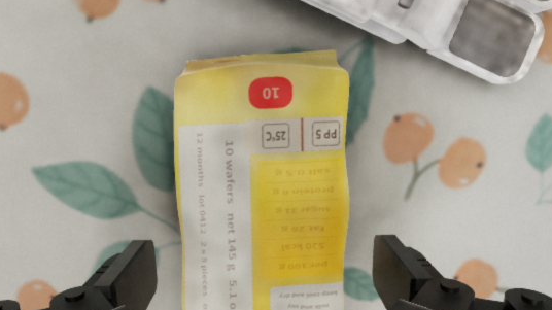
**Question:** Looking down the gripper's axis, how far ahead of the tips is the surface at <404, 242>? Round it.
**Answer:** 3 cm

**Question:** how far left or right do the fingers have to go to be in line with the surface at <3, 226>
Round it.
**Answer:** 12 cm left

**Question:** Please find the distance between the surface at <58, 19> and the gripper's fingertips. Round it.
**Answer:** 13 cm

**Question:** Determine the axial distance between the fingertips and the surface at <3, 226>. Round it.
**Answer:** 3 cm

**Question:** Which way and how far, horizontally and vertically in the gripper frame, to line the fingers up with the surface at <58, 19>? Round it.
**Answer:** 9 cm left and 9 cm up

